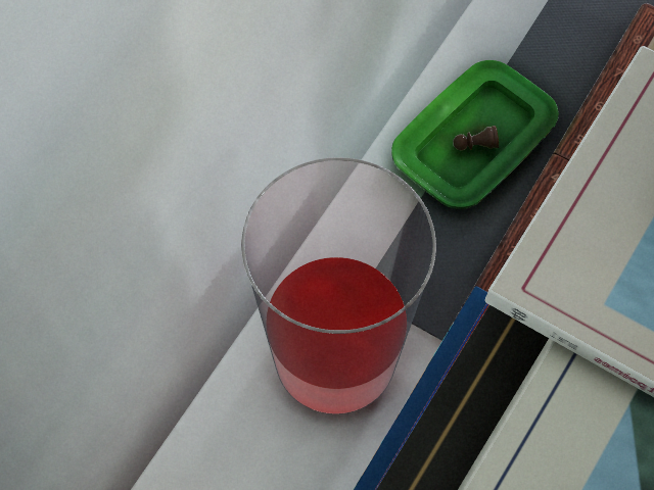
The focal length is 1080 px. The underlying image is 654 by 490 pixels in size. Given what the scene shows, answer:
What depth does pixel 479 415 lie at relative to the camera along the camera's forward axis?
363 mm

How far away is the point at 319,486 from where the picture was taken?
0.629 meters

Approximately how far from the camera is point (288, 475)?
2.072 feet

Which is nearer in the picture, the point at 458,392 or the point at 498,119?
the point at 458,392

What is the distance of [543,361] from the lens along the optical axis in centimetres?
32.7

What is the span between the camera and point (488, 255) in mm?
690

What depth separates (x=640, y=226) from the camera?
0.336m

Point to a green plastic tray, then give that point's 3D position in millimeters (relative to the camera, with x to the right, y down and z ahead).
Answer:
[431,142], at (70, -69, 722)

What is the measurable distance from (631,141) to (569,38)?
43.4cm

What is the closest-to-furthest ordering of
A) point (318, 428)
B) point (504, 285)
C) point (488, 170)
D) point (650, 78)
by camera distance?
point (504, 285), point (650, 78), point (318, 428), point (488, 170)

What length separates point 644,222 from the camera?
336 millimetres

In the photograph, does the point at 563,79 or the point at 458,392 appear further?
the point at 563,79

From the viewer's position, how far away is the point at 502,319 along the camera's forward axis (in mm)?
378

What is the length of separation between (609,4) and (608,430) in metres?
0.525

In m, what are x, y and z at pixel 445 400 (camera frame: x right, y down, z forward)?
(0.040, 0.053, 0.365)

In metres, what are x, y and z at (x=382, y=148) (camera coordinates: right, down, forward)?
(0.037, -0.065, 0.726)

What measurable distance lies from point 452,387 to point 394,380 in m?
0.291

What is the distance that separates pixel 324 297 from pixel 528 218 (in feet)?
0.483
